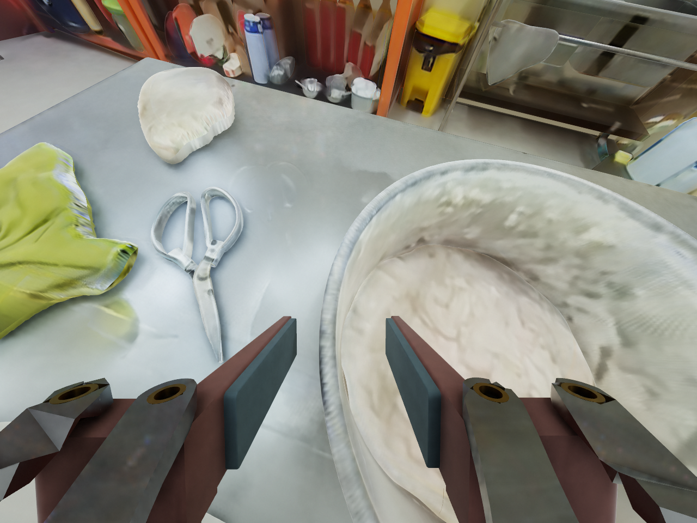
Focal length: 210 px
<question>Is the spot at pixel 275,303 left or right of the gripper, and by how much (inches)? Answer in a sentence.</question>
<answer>Relative to the jaws, the side-to-side position of the spot at pixel 275,303 is 2.8 in left.</answer>
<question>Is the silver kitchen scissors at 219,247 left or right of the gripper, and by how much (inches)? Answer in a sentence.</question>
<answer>Relative to the jaws, the side-to-side position of the silver kitchen scissors at 219,247 is 5.4 in left.</answer>
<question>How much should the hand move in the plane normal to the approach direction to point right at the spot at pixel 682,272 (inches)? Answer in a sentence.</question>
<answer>Aligning the claw with the spot at pixel 682,272 in gripper coordinates takes 8.4 in right and 1.2 in up.</answer>
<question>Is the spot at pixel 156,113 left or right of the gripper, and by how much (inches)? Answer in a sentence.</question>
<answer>Relative to the jaws, the side-to-side position of the spot at pixel 156,113 is 10.4 in left.</answer>
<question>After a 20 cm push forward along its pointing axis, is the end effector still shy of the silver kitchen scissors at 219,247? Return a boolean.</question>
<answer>False</answer>
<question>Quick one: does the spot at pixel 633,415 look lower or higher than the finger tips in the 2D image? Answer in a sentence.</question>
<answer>In the 2D image, the spot at pixel 633,415 appears lower than the finger tips.</answer>
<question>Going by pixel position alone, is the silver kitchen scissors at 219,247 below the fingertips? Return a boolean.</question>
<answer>False.</answer>
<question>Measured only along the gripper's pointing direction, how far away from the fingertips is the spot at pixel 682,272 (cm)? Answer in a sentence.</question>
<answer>The approach depth from the fingertips to the spot at pixel 682,272 is about 2.3 cm.</answer>
